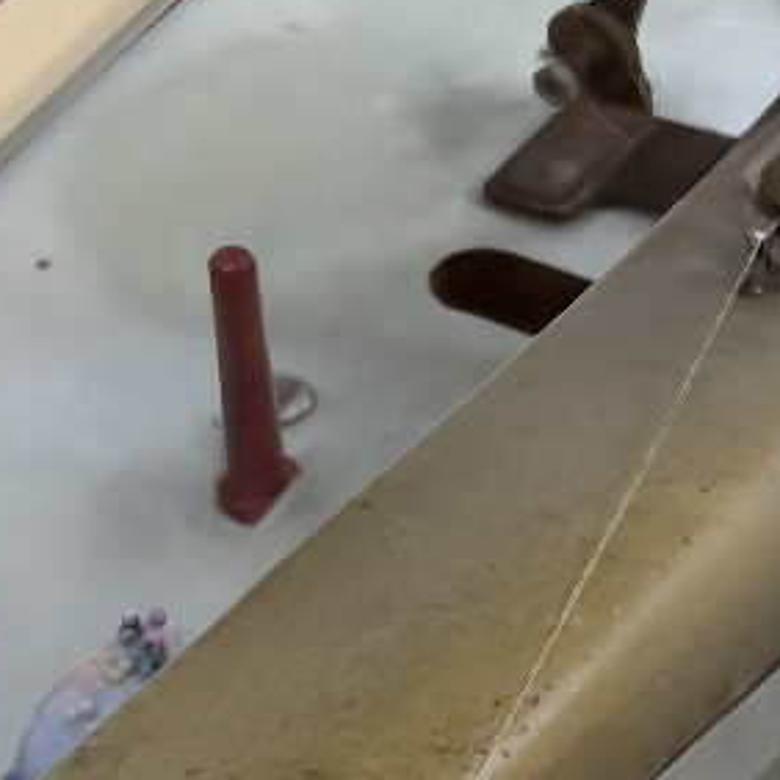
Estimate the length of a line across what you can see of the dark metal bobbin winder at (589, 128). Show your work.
True size ≈ 5.5 cm
Edge pixels: (476, 205), (652, 86)
Apparent size = √((652 - 476)² + (205 - 86)²) = 212 px
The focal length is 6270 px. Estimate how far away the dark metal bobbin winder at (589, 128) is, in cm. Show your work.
Depth = focal length × true size / apparent size = 6270 × 5.5 / 212 = 162.7 cm
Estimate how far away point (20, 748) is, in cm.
139.4
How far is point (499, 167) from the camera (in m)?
1.594
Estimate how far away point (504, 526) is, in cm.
116.3
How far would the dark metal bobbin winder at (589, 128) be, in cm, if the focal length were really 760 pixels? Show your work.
Depth = focal length × true size / apparent size = 760 × 5.5 / 212 = 19.7 cm
